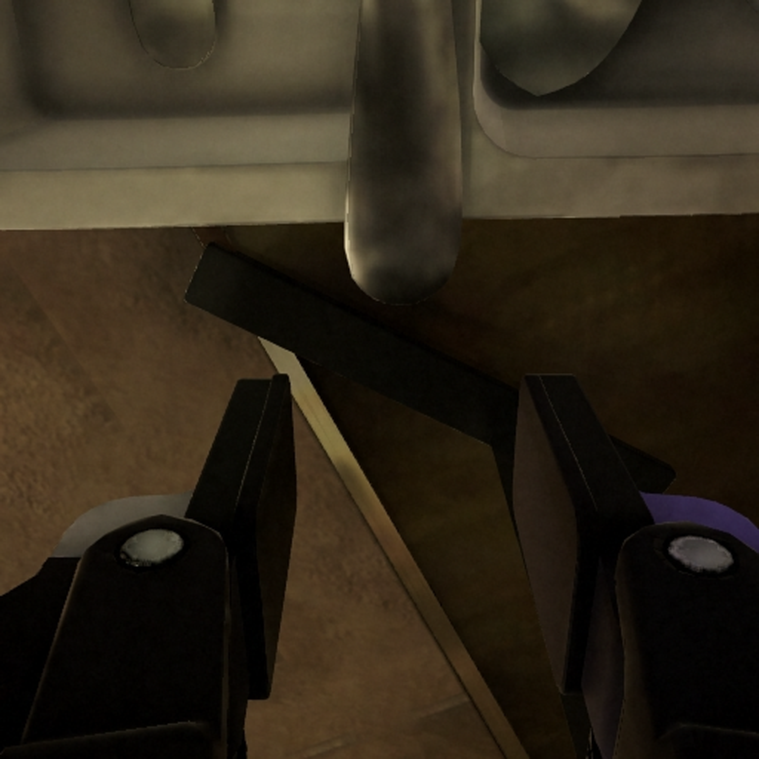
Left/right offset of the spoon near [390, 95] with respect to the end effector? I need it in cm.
0.2 cm to the left
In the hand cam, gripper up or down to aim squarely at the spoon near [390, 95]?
Up
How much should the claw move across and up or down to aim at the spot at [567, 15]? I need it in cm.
3.1 cm to the right, 5.5 cm up
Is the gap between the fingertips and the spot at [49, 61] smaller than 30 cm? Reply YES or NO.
YES
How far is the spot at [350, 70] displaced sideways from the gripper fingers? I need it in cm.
1.0 cm to the left
